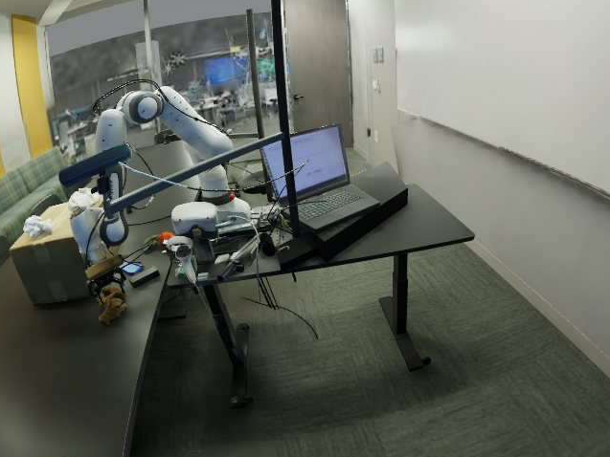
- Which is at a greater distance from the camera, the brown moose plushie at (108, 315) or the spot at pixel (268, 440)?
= spot at pixel (268, 440)
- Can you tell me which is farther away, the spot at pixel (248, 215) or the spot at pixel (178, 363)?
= spot at pixel (178, 363)
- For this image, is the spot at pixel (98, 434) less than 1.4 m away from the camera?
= Yes.
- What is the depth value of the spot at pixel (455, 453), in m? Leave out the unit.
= 1.17
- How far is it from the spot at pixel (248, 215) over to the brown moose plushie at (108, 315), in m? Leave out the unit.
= 0.67
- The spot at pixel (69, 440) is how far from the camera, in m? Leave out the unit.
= 0.66
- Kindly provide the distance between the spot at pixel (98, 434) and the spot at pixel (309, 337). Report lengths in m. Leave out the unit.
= 1.41
